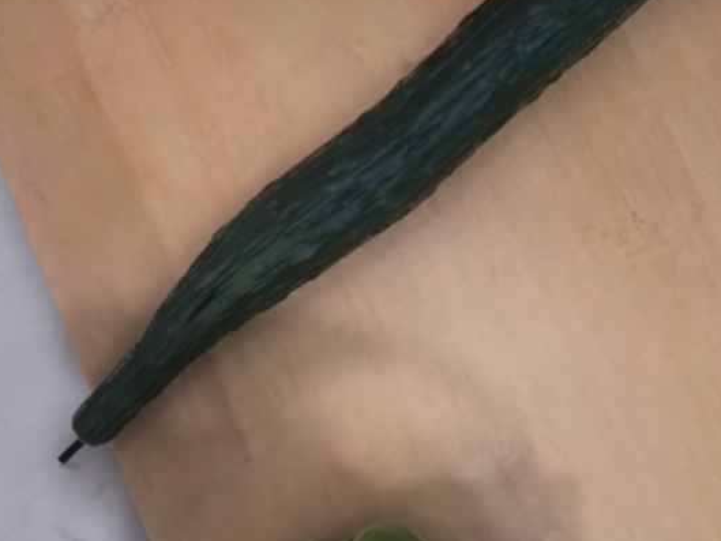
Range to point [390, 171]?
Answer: ~24.5 centimeters
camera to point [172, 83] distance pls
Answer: ~29.4 centimeters
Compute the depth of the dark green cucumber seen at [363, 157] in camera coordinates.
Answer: ~24.4 centimeters
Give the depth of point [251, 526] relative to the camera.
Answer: ~26.4 centimeters
